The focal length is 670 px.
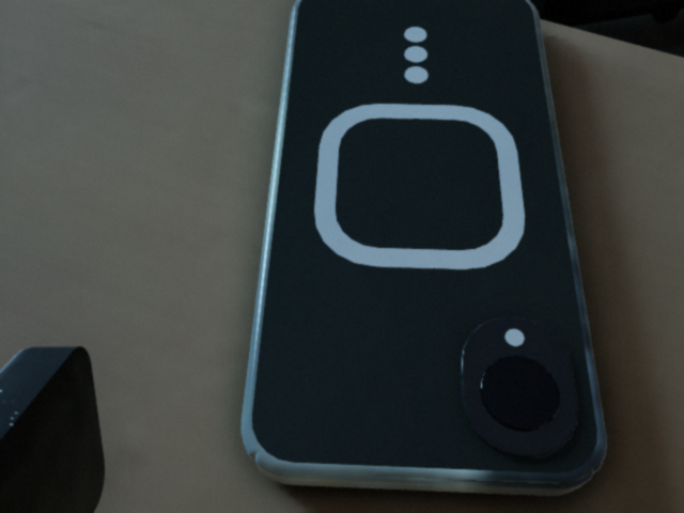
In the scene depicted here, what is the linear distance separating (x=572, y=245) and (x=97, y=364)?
0.112 meters

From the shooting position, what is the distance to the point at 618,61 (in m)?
0.201

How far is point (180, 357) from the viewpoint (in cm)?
15.4

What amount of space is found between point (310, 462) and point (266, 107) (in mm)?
105

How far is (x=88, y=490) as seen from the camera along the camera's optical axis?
0.082 meters

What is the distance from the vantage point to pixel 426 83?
0.597 feet

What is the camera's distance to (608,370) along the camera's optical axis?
0.151 metres

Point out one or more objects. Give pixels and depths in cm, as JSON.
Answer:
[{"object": "black phone", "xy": [389, 292], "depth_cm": 14.9}]

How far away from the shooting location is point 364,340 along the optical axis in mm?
143

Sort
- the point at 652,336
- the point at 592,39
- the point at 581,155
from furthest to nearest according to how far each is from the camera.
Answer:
the point at 592,39 > the point at 581,155 > the point at 652,336

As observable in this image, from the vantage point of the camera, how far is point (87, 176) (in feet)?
0.595

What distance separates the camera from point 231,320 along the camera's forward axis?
0.159 meters

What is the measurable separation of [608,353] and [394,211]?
0.193ft

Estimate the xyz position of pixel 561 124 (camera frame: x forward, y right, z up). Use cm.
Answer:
(18.9, 6.2, 3.7)

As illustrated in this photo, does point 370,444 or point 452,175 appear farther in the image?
point 452,175

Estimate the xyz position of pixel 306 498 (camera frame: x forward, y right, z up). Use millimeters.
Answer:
(138, -7, -50)

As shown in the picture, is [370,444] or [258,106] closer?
[370,444]

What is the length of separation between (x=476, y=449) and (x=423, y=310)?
3.1 centimetres
